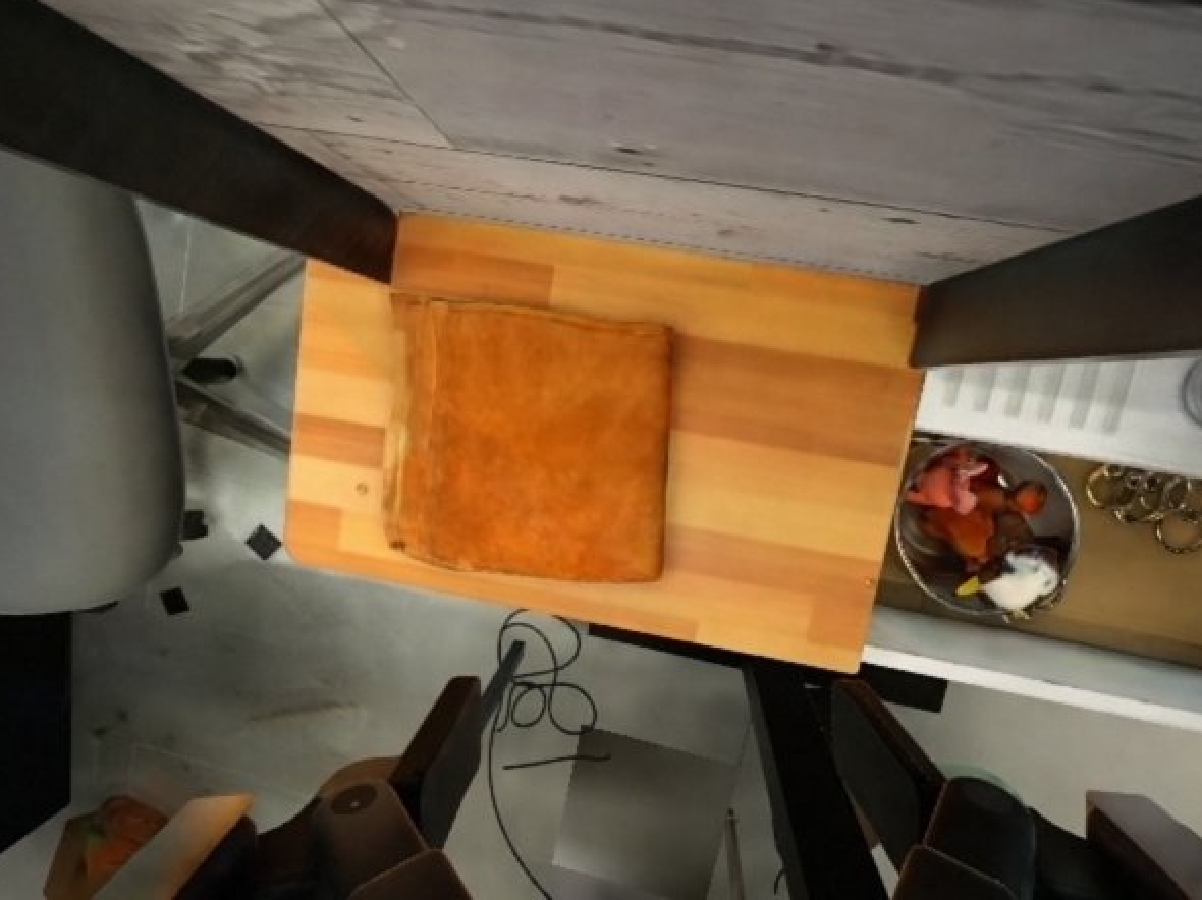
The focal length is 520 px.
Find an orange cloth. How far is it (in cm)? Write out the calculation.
Location: (479, 428)
Edges: (389, 433), (669, 447)
Span in the image = sqrt((669 - 389)^2 + (447 - 433)^2) = 280 px
True span ≈ 18.5 cm
Depth = focal length * true span / span in the image = 520 * 18.5 / 280 = 34.4 cm
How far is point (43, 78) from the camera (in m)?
0.150
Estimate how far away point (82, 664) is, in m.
1.078
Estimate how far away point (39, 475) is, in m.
0.447
